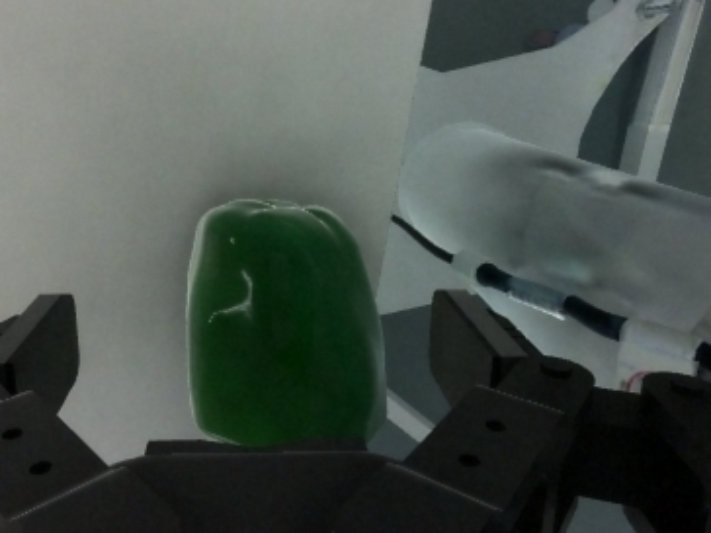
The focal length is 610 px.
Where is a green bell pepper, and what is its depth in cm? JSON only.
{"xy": [250, 366], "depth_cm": 19.2}
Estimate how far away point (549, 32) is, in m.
0.918
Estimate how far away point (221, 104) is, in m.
0.238
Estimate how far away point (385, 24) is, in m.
0.232
